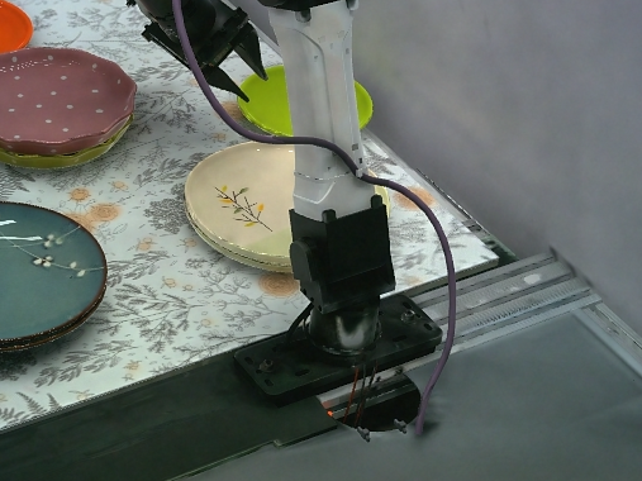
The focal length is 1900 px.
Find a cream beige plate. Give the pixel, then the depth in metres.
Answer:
(238, 257), 1.886 metres

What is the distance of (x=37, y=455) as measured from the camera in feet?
5.435

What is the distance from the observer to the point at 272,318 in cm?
183.9

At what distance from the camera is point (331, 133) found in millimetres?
1682

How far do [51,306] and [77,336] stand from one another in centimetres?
3.7

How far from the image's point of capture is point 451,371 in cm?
180.8

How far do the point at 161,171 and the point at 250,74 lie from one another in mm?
225

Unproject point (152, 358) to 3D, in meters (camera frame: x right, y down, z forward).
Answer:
(-0.158, 0.111, 1.772)

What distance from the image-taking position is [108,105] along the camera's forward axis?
6.721 feet

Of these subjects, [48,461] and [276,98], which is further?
[276,98]

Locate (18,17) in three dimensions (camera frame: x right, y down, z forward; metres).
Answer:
(-0.351, -0.259, 2.200)

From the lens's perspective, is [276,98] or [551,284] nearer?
[551,284]

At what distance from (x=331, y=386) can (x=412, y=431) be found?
3.54 inches

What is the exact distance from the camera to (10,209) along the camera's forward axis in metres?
1.870

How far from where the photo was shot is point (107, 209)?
1949mm

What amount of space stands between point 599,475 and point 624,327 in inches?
8.80

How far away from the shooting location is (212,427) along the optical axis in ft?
5.596

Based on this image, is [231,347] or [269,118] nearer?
[231,347]

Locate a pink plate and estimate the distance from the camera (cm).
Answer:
(33, 105), 204.0 cm
